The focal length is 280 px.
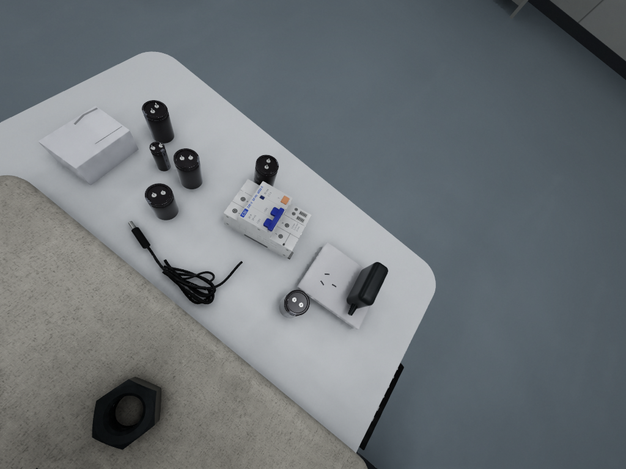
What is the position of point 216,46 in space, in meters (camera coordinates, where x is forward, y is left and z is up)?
(1.443, 0.494, 0.968)

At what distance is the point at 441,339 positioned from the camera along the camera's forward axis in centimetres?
120.9

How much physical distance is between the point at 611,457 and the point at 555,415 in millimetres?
310

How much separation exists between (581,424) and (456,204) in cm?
112.2

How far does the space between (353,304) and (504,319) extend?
4.395ft

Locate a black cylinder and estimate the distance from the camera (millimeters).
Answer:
(154, 192), 334 millimeters

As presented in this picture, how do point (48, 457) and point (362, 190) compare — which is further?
point (362, 190)

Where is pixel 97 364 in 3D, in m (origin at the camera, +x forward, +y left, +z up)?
(0.262, 0.201, -0.122)

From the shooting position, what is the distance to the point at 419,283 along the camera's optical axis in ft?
1.445

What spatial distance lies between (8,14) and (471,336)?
243.9 cm

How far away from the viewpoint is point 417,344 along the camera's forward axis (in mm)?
1173

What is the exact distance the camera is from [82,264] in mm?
287

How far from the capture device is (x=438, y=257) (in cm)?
135.6

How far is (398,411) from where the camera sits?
1060mm

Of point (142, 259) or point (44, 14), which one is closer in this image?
point (142, 259)

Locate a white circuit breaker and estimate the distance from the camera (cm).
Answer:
[275, 229], 36.5 cm

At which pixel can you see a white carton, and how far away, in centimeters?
(95, 132), 34.5 centimeters

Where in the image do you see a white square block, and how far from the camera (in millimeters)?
[324, 279], 376 millimeters

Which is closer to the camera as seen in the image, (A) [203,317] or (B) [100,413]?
(B) [100,413]

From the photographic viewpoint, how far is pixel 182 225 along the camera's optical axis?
0.374 metres

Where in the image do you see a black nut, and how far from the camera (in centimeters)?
[105, 424], 23.2 centimeters

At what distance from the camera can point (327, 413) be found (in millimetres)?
343
